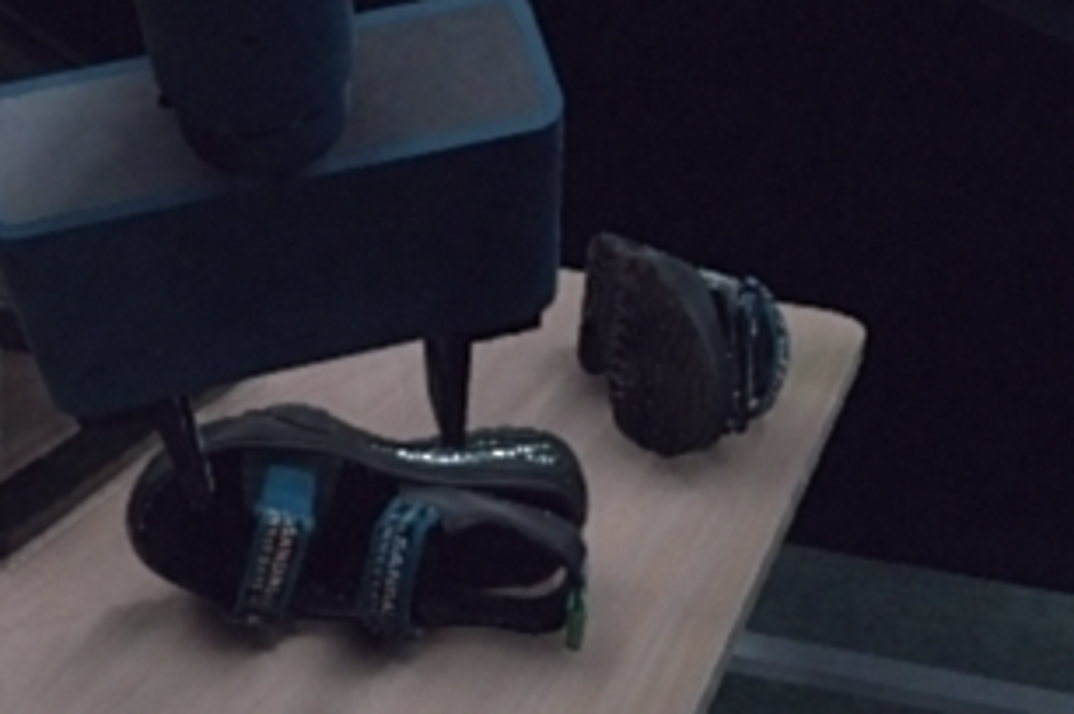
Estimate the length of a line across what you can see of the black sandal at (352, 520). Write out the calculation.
Actual size ≈ 17.1 cm
Edges: (130, 500), (587, 543)
Size in pixels = √((587 − 130)² + (543 − 500)²) = 459 px
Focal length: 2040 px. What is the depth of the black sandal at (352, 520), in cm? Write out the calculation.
Distance = focal length × actual size / size in pixels = 2040 × 17.1 / 459 = 76.0 cm
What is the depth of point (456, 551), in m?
0.808
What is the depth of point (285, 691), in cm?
73.5
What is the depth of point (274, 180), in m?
0.485
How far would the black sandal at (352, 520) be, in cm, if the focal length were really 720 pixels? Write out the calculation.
Distance = focal length × actual size / size in pixels = 720 × 17.1 / 459 = 26.8 cm
